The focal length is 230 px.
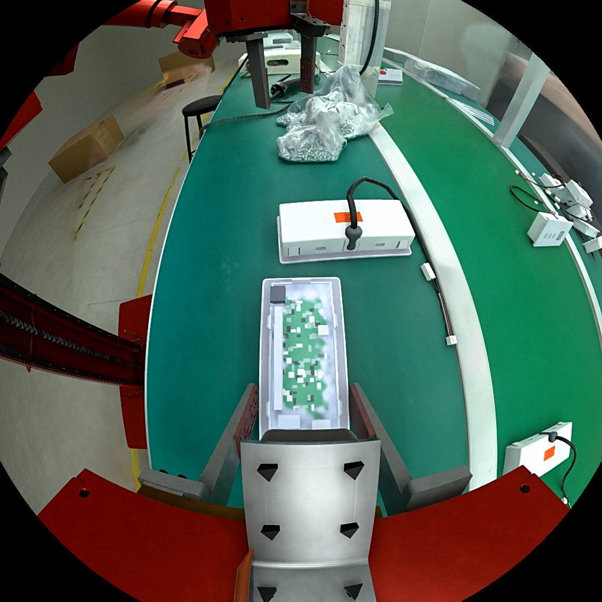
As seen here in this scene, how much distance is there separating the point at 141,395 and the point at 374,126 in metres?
0.985

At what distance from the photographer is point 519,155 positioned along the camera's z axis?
395mm

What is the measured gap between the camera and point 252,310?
0.208m

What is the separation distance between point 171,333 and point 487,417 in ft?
1.053

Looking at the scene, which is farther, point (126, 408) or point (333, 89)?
point (126, 408)

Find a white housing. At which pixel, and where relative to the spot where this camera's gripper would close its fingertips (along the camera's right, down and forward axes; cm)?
(329, 217), offset (2.5, -14.6, 6.0)

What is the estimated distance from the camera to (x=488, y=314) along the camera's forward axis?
207mm

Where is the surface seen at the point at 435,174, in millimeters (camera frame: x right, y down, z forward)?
(219, -205, 298)

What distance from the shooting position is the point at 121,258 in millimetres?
1164

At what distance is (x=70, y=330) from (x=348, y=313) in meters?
0.624

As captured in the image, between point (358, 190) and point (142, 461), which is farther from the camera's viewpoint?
point (142, 461)

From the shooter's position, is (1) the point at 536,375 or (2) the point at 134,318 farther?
(2) the point at 134,318

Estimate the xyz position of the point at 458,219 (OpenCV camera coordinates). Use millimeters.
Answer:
(217, -112, 260)

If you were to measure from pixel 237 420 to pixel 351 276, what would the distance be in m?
0.163

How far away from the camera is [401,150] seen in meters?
0.320

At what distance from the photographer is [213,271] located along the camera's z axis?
22.4cm

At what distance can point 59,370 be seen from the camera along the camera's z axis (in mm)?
284

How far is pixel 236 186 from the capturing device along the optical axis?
0.891 ft
